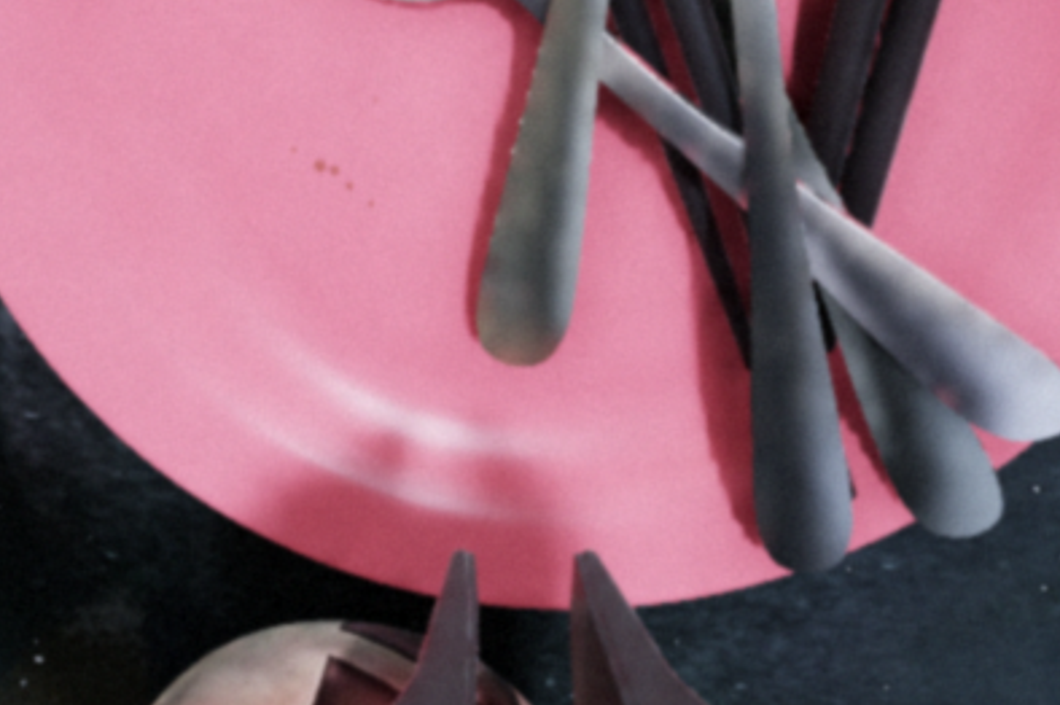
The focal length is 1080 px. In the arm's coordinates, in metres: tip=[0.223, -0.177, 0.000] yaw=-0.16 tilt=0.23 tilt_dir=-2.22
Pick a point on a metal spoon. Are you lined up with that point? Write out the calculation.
Metal spoon: at (523, 329)
Spot straight below the gripper: (536, 332)
Gap right in the image ≈ -0.003 m
Gap up in the image ≈ 0.000 m
Image right, in the arm's axes = (cos(yaw), sin(yaw)) = (cos(-0.16), sin(-0.16)) = (0.987, -0.159)
Image up, in the arm's axes = (-sin(yaw), cos(yaw)) = (0.159, 0.987)
Move = gap right × image right + gap up × image up = -0.003 × (0.987, -0.159) + 0.000 × (0.159, 0.987) = (-0.003, 0.000) m
New position = tip + move = (0.223, -0.177) + (-0.003, 0.000) = (0.220, -0.177) m
Length of the move = √((-0.003)² + 0.000²) = 0.003 m
Lined up (within 0.02 m)? 0.003 < 0.02, so yes
